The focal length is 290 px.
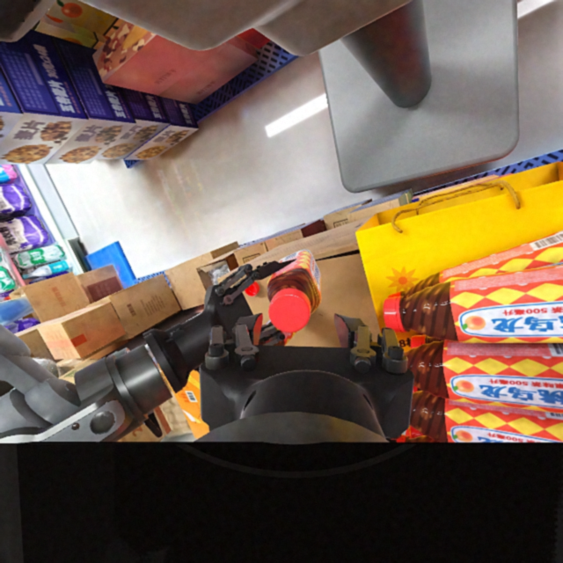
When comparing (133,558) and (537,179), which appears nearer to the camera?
(133,558)

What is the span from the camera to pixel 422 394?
351mm

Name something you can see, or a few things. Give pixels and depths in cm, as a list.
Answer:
- red capped tea bottle [309,281]: 30.4 cm
- small brown carton [62,331]: 131.1 cm
- stacked tea bottle [498,312]: 24.8 cm

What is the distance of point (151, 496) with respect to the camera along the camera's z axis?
0.050ft

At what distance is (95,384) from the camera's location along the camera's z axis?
247mm

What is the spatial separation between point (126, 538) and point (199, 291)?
1.776 metres

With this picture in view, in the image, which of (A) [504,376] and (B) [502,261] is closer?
(A) [504,376]

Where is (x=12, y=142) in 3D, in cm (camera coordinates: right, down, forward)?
(-100.1, -51.6, 107.5)

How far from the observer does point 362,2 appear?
300 millimetres

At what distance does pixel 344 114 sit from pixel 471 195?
80.0cm

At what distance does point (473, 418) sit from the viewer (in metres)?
0.302

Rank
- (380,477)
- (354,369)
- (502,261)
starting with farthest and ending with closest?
(502,261), (354,369), (380,477)

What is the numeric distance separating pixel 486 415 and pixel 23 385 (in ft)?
1.432

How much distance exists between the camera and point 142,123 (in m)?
1.344

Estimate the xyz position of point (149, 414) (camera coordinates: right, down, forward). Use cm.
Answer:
(-15.4, 15.6, 33.8)

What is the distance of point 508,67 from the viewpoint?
83.5cm

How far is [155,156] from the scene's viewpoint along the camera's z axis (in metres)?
1.806

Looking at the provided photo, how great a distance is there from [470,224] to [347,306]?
1.209 feet
